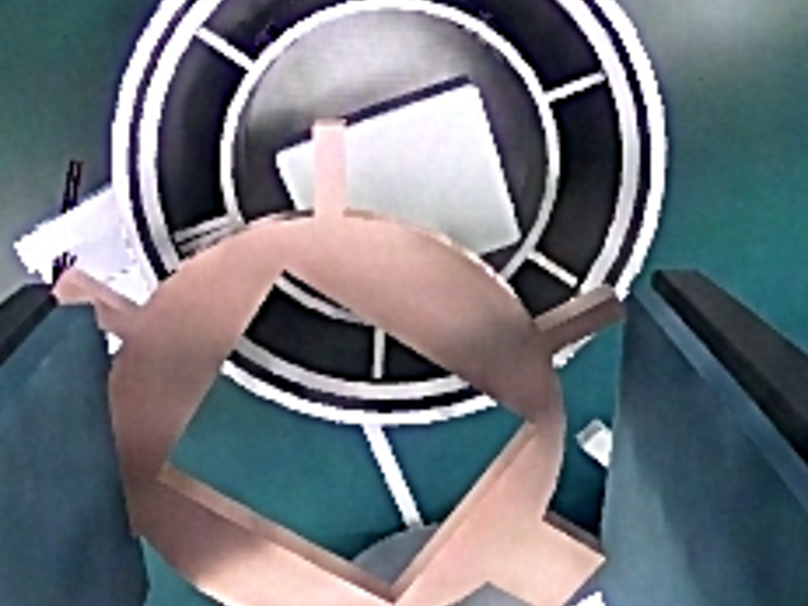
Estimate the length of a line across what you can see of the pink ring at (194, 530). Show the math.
True size ≈ 4.3 cm
Opposite edges: (119, 471), (621, 305)
Apparent size = √((621 − 119)² + (471 − 305)²) = 529 px
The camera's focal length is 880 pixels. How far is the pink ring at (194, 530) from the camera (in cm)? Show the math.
Distance from the camera = focal length × true size ÷ apparent size = 880 × 4.3 ÷ 529 = 7.2 cm
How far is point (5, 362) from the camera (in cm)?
5.4
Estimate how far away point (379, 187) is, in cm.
8.7
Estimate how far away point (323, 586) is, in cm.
7.6
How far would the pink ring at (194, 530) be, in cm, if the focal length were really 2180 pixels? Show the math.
Distance from the camera = focal length × true size ÷ apparent size = 2180 × 4.3 ÷ 529 = 17.7 cm
